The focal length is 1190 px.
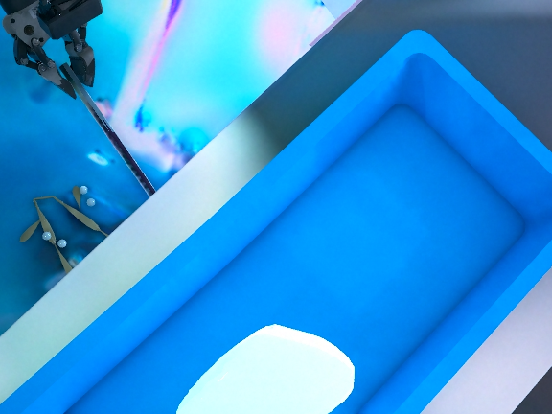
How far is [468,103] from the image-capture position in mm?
1008

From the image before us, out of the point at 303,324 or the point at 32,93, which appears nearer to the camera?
the point at 303,324

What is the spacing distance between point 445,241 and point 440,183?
0.05 meters

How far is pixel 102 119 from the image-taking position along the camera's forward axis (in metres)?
1.46

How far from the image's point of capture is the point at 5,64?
150.1 centimetres

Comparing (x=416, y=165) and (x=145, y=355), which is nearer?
(x=145, y=355)

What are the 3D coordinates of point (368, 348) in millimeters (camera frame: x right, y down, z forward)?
(77, 118, 991)

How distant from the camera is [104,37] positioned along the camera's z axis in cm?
153.2

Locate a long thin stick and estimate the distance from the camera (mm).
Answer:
[116, 145], 1457 mm

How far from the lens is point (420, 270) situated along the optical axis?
1017 mm

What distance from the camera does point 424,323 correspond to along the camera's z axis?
1.00m

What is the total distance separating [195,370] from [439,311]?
0.701 feet

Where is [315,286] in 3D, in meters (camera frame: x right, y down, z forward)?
(0.033, 0.066, 0.998)

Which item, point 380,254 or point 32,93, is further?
point 32,93

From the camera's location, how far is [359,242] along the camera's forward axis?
39.96 inches

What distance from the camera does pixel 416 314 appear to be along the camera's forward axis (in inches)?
39.60

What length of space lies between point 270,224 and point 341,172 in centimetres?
8.0

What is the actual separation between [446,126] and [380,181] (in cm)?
7.7
